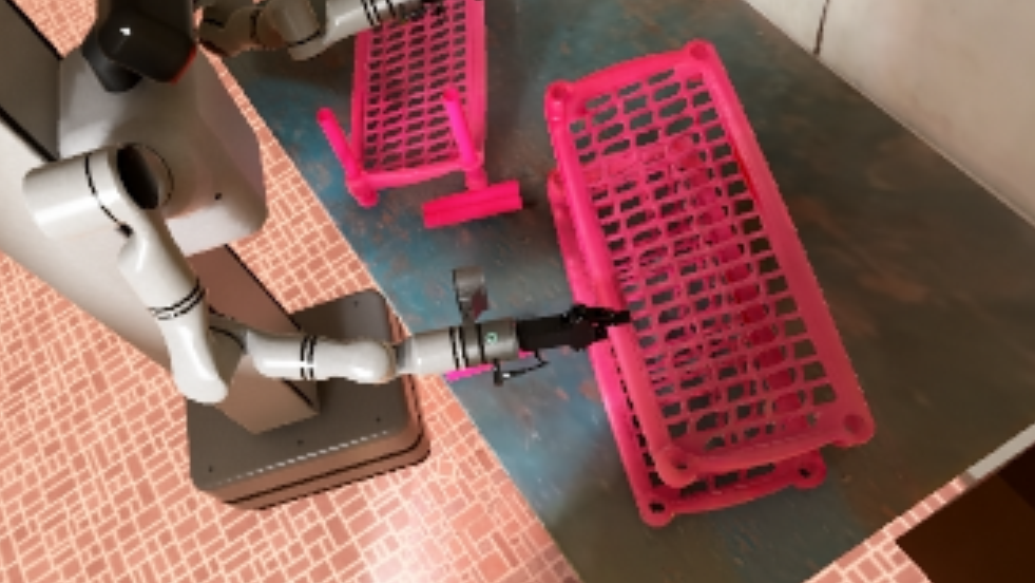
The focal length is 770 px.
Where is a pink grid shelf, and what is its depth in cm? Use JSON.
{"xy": [843, 384], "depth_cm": 88.2}
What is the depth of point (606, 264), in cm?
101.1
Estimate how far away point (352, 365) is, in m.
0.942
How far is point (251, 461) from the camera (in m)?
1.728
